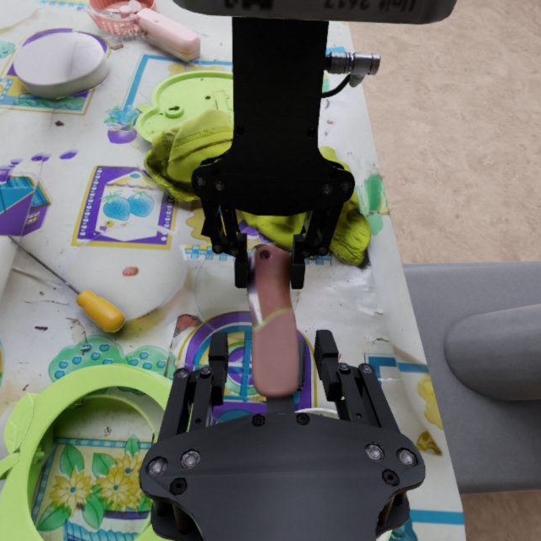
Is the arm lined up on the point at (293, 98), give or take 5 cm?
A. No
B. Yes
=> A. No
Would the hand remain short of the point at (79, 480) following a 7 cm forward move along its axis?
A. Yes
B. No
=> B. No
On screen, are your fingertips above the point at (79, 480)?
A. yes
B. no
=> A. yes
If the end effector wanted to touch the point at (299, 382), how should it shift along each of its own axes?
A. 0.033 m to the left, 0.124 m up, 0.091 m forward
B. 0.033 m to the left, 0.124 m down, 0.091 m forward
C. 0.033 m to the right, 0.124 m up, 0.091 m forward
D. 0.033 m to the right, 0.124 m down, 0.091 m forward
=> D. 0.033 m to the right, 0.124 m down, 0.091 m forward
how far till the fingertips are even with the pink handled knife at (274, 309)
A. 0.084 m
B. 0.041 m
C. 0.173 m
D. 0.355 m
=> B. 0.041 m
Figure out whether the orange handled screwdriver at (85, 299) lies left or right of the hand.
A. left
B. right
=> A. left
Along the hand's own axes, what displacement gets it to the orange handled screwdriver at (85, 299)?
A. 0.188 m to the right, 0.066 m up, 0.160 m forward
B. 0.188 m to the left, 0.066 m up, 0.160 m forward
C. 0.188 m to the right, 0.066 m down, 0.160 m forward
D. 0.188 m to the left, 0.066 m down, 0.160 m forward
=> D. 0.188 m to the left, 0.066 m down, 0.160 m forward
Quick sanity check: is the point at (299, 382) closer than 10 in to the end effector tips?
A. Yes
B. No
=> A. Yes
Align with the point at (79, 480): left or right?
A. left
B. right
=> A. left
